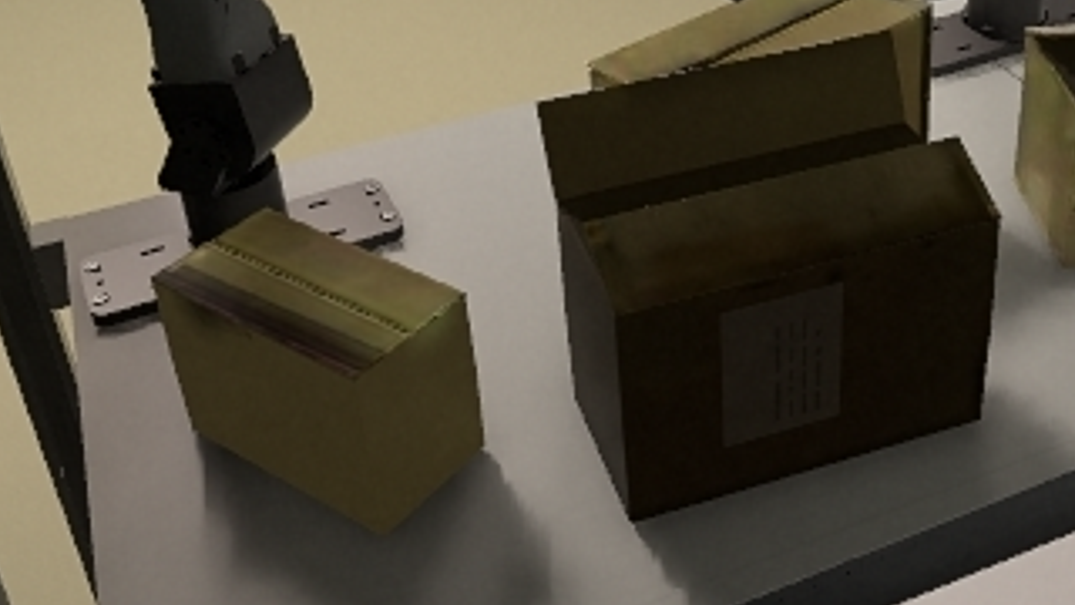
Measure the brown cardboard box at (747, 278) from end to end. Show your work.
Actual size ≈ 22.9 cm
Edges: (564, 316), (1000, 226)
Size in the image = √((1000 - 564)² + (316 - 226)²) = 445 px
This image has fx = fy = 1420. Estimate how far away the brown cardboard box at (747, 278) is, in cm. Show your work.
Distance from the camera = focal length · actual size / size in the image = 1420 · 22.9 / 445 = 73.1 cm
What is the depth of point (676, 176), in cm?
75.7
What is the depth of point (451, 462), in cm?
75.2
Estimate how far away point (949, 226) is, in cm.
70.2
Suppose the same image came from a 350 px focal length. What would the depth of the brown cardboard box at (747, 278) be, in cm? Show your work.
Distance from the camera = focal length · actual size / size in the image = 350 · 22.9 / 445 = 18.0 cm
